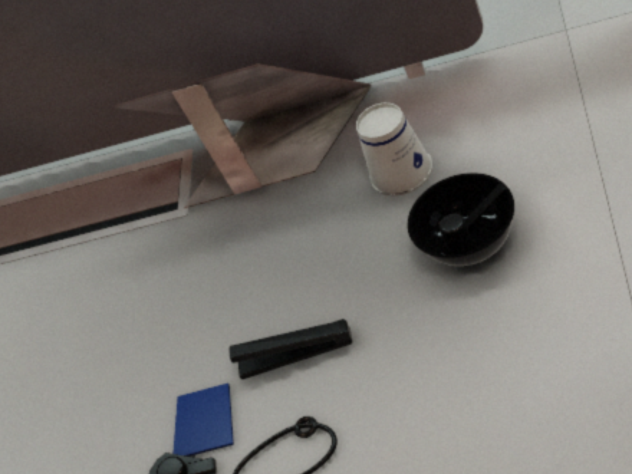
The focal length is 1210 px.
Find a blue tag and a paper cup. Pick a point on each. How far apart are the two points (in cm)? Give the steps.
Blue tag: pixel (200, 427), depth ≈ 126.5 cm
Paper cup: pixel (391, 158), depth ≈ 138.0 cm
Offset across the image ≈ 34.6 cm
Depth offset = 138.0 - 126.5 = 11.5 cm
Distance = √(offset across the image² + depth offset²) = √(34.6² + 11.5²) = 36.5 cm
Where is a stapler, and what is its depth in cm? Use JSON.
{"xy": [253, 352], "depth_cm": 127.3}
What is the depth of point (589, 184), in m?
1.35
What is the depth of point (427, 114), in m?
1.49
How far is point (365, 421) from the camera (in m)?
1.22
